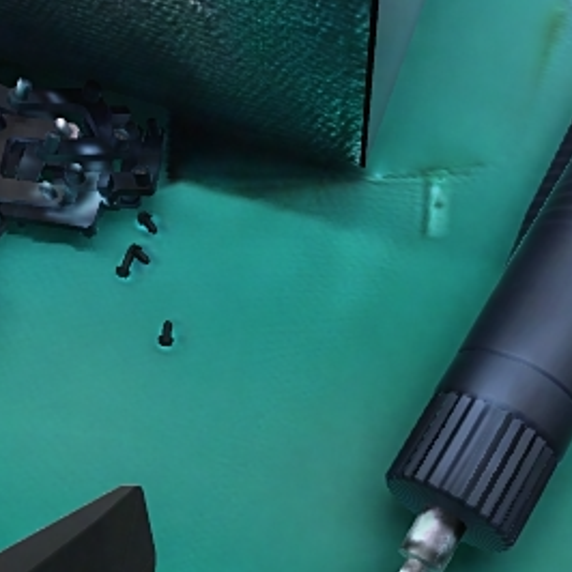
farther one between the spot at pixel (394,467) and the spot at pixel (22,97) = spot at pixel (22,97)
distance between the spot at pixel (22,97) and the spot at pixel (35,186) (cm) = 2.1
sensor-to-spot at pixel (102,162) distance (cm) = 23.1
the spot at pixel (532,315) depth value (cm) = 17.9
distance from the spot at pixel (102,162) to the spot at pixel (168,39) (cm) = 3.6
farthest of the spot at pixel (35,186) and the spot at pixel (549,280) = spot at pixel (35,186)
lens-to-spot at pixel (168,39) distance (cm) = 21.6
